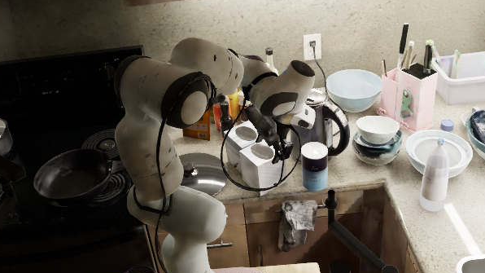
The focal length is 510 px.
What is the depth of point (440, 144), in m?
1.451
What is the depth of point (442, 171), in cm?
147.3
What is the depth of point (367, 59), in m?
2.152
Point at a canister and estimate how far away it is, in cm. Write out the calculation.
Position in the image: (313, 163)
Opposite edges: (314, 141), (314, 190)
Size in pixels = 190 - 141 = 49 px
Real size ≈ 15.9 cm
Depth = focal length * real size / size in pixels = 510 * 15.9 / 49 = 165.5 cm
